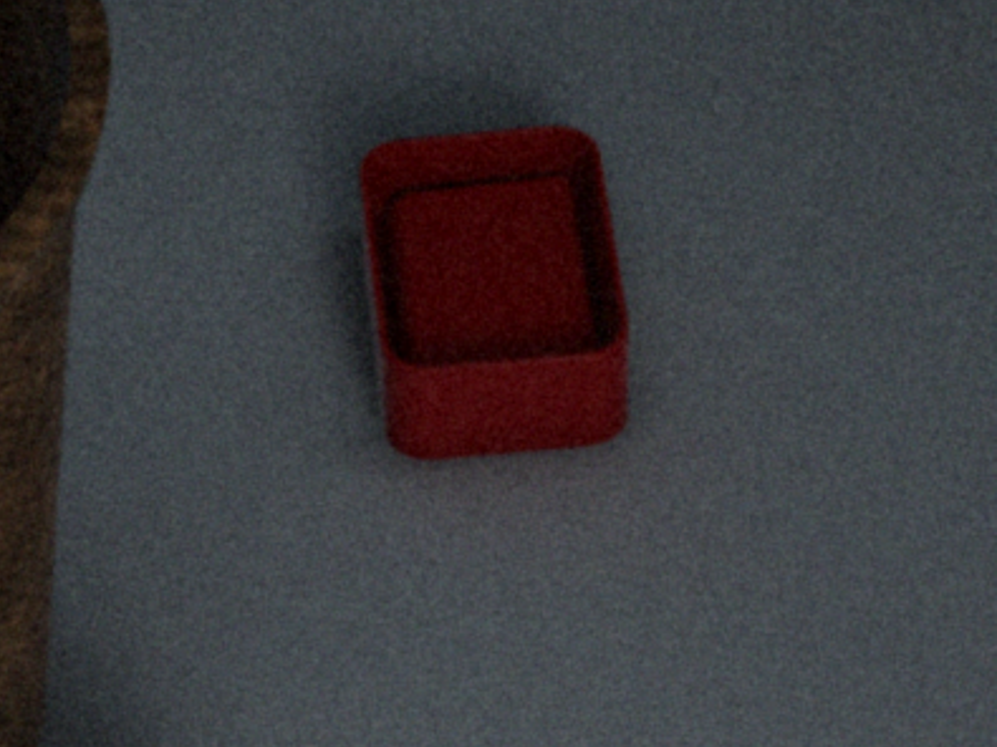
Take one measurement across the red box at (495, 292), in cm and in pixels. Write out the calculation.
Real size ≈ 7.7 cm
Edges: (368, 304), (620, 281)
Apparent size = √((620 − 368)² + (304 − 281)²) = 253 px
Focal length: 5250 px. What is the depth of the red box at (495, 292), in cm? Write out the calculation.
Depth = focal length × real size ÷ apparent size = 5250 × 7.7 ÷ 253 = 159.8 cm
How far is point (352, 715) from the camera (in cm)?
153.2
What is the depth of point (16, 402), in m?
1.364
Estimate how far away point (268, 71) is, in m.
1.722
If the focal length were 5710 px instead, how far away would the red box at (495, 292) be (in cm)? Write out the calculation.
Depth = focal length × real size ÷ apparent size = 5710 × 7.7 ÷ 253 = 173.8 cm
